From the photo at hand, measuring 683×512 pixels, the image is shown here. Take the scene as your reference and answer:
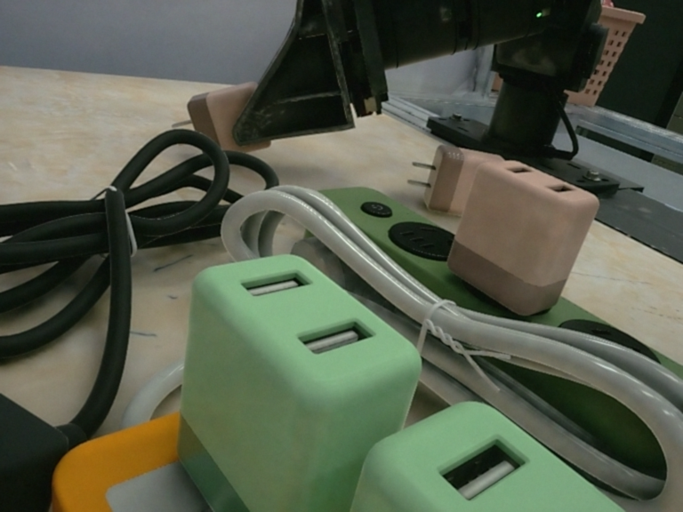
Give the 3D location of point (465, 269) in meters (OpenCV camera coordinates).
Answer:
(0.048, 0.005, 0.226)

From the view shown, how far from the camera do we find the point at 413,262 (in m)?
0.244

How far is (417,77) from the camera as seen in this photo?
86.7cm

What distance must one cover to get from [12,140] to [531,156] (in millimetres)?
420

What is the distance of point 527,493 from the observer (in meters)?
0.072

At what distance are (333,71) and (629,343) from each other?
9.21 inches

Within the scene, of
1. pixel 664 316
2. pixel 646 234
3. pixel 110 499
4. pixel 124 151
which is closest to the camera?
pixel 110 499

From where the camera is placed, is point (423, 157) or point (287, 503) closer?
point (287, 503)

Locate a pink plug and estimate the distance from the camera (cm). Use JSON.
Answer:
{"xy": [537, 246], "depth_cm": 20.1}

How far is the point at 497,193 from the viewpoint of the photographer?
210mm

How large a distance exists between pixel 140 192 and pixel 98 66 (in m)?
0.455

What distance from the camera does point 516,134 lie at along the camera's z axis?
0.536m

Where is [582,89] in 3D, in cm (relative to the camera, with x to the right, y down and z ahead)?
(22.0, -15.2, 53.0)

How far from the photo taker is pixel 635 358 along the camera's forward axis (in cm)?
17.0

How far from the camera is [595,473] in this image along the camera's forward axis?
174 mm

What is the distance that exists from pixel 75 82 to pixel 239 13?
0.805 ft

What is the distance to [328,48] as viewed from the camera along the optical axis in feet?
1.156

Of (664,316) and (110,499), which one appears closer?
(110,499)
